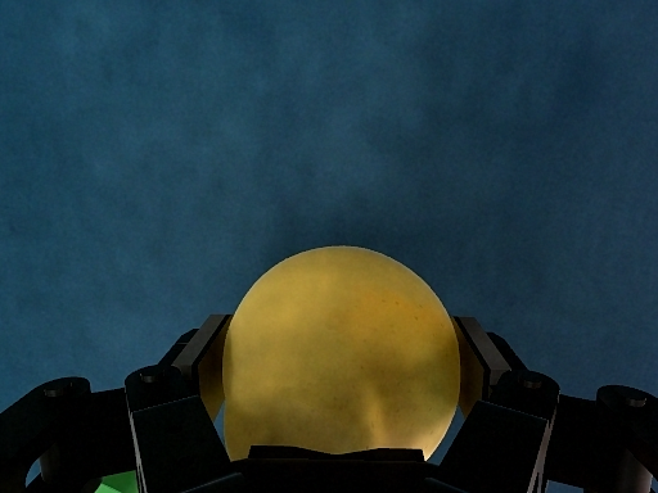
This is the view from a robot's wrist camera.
Q1. does the surface at x=594, y=247 exceed 10 centimetres in distance from the camera
True or false?
A1. true

Q2. How far into the scene is the surface at x=58, y=80, counting from the camera? A rough figure will do.
A2. 22 centimetres

Q3. Report the depth value at the surface at x=555, y=32. A rough figure will do.
A3. 20 centimetres

Q4. The surface at x=386, y=134 closer than 10 centimetres to the lens? True or false?
A4. false

Q5. does the surface at x=280, y=338 sit further than 8 centimetres away from the lens
True or false?
A5. true

Q6. Straight-line distance, the surface at x=386, y=134 to the surface at x=594, y=247? A rough figure will do.
A6. 12 centimetres

Q7. Give me the direct distance from the surface at x=58, y=80 to the surface at x=204, y=182. A rough figure will do.
A7. 8 centimetres

